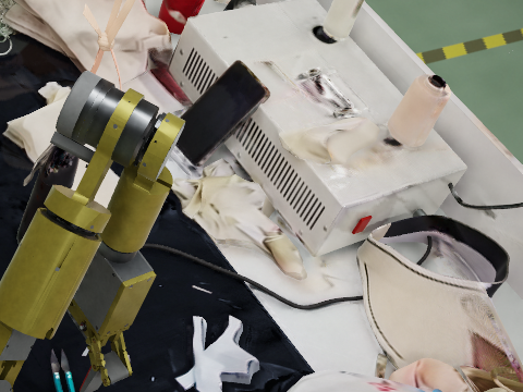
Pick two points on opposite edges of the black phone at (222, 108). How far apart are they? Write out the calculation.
True span ~ 15.7 cm
Edge pixels: (180, 151), (255, 75)
Span in pixels = sqrt((255 - 180)**2 + (151 - 75)**2) = 107 px
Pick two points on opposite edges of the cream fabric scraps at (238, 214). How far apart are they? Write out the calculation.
True span ~ 20.6 cm
Edge pixels: (199, 178), (306, 278)
Span in pixels = sqrt((306 - 199)**2 + (278 - 178)**2) = 146 px
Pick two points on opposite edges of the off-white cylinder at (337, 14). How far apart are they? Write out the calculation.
True span ~ 4.3 cm
Edge pixels: (329, 10), (354, 22)
Span in pixels = sqrt((354 - 329)**2 + (22 - 10)**2) = 28 px
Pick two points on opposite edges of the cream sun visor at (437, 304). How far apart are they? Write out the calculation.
True span ~ 16.7 cm
Edge pixels: (366, 313), (491, 298)
Span in pixels = sqrt((491 - 366)**2 + (313 - 298)**2) = 126 px
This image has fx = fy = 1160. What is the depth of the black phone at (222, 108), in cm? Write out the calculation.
Depth = focal length * true span / span in pixels = 1160 * 15.7 / 107 = 170.2 cm
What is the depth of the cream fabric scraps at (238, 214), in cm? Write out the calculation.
Depth = focal length * true span / span in pixels = 1160 * 20.6 / 146 = 163.7 cm
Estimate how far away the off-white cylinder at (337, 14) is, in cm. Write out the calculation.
Depth = focal length * true span / span in pixels = 1160 * 4.3 / 28 = 178.1 cm
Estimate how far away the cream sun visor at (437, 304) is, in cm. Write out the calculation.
Depth = focal length * true span / span in pixels = 1160 * 16.7 / 126 = 153.7 cm
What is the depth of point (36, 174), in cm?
156.3
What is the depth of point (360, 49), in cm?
183.6
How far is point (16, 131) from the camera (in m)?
1.569
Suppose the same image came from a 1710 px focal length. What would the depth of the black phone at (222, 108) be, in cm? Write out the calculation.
Depth = focal length * true span / span in pixels = 1710 * 15.7 / 107 = 250.9 cm
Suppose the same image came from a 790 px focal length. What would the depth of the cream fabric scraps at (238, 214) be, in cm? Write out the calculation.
Depth = focal length * true span / span in pixels = 790 * 20.6 / 146 = 111.5 cm
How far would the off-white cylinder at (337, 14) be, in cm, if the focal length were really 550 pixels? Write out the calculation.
Depth = focal length * true span / span in pixels = 550 * 4.3 / 28 = 84.5 cm
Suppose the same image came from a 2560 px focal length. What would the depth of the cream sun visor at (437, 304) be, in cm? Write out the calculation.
Depth = focal length * true span / span in pixels = 2560 * 16.7 / 126 = 339.3 cm
